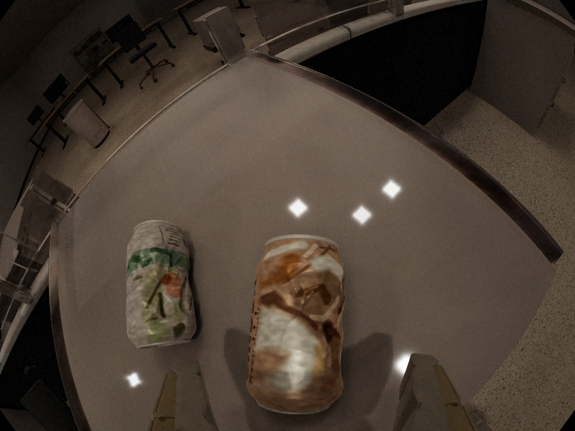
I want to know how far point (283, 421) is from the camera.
approximately 14 cm
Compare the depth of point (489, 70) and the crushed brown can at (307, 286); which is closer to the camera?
the crushed brown can at (307, 286)
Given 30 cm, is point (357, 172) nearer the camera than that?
yes
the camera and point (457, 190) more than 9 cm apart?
yes
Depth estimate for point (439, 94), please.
approximately 107 cm
